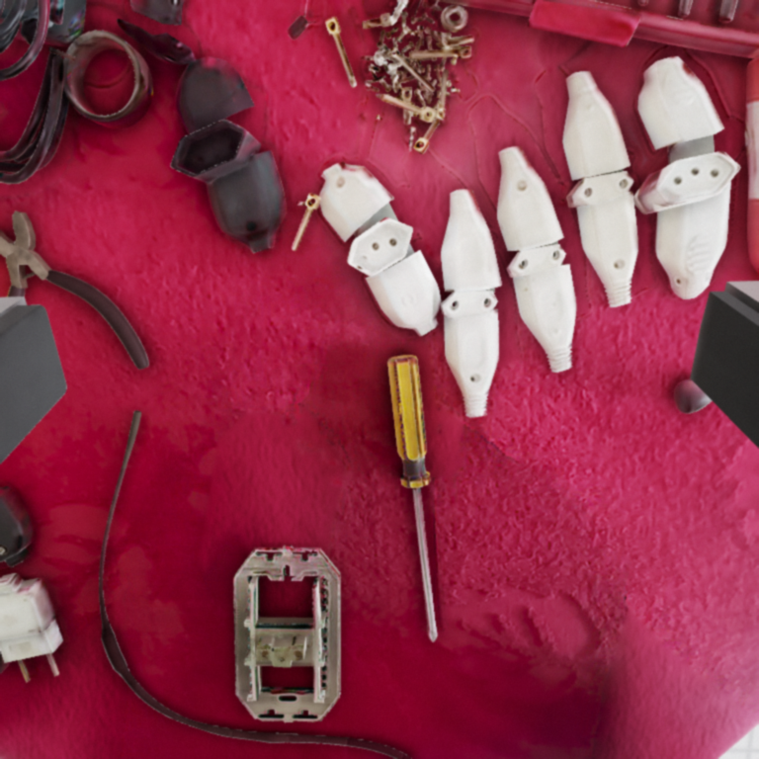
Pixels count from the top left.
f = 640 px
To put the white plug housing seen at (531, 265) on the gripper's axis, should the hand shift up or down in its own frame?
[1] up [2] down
2
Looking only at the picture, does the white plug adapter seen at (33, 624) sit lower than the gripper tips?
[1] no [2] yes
2
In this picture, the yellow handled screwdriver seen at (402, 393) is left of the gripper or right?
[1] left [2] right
2
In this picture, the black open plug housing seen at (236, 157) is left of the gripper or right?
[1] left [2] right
1
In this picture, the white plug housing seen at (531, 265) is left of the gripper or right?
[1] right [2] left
1
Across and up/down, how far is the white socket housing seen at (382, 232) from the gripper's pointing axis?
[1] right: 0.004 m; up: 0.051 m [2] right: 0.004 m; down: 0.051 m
2
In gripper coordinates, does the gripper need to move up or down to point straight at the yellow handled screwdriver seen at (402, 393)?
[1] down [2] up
1
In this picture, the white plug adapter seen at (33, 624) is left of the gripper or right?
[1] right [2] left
2
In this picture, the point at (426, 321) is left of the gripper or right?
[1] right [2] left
1
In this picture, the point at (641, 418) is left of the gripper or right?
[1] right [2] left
1
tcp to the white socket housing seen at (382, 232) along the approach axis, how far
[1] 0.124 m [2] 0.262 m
2
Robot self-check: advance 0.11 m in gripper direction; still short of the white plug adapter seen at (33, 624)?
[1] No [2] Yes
2
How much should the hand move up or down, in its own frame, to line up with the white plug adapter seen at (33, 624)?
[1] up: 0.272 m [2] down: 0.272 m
2
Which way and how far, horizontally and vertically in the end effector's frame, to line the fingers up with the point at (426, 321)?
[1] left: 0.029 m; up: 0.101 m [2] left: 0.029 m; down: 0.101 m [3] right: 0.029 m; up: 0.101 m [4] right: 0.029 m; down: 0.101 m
4
